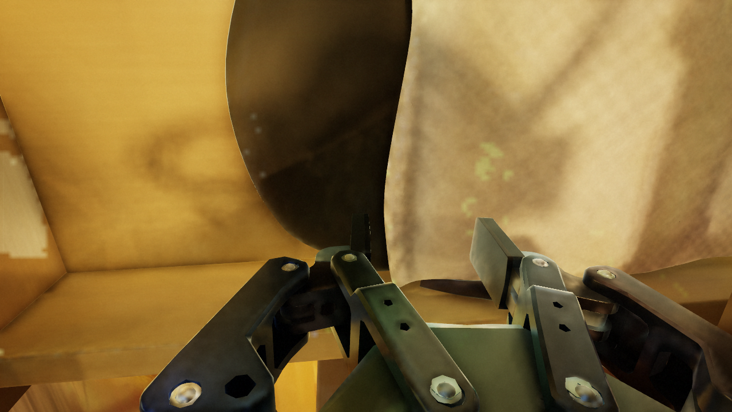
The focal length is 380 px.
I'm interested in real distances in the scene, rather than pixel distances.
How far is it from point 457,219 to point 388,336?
0.384 feet

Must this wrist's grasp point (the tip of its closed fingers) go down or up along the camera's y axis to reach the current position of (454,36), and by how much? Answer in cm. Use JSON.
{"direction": "up", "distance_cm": 8.0}

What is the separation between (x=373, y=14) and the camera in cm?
16.7

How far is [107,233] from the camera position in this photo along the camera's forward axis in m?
0.214

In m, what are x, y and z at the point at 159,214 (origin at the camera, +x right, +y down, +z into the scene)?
(-0.116, 0.005, 0.213)

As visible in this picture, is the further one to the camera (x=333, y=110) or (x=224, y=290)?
(x=224, y=290)

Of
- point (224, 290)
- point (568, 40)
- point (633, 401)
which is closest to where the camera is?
point (633, 401)

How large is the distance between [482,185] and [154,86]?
0.552ft

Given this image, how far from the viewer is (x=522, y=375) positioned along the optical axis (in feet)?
0.268

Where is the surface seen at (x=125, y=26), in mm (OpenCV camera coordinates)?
(-112, -84, 176)

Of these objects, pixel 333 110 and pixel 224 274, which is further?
pixel 224 274

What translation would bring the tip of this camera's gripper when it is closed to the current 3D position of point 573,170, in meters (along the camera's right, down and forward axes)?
(0.076, -0.029, 0.012)

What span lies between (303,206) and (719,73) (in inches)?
8.07

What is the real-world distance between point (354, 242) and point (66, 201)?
174 millimetres

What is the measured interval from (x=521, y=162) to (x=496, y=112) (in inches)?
1.10

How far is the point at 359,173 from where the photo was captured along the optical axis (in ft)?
0.618

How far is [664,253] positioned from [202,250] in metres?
0.264

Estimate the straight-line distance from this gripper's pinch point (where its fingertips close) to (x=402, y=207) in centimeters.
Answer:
1.5

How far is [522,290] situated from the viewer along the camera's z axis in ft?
0.371

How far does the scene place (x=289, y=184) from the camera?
187 millimetres

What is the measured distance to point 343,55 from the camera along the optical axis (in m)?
0.171

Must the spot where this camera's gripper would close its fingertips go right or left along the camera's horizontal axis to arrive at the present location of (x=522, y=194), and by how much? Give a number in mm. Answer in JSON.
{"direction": "right", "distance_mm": 53}

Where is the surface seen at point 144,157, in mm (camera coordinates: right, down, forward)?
(-117, -26, 200)

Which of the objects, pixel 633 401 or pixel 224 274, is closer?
pixel 633 401

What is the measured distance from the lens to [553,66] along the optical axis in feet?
0.523

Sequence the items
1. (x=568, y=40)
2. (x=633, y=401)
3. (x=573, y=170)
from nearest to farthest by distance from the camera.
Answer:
(x=633, y=401)
(x=568, y=40)
(x=573, y=170)

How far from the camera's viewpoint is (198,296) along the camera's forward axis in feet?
0.656
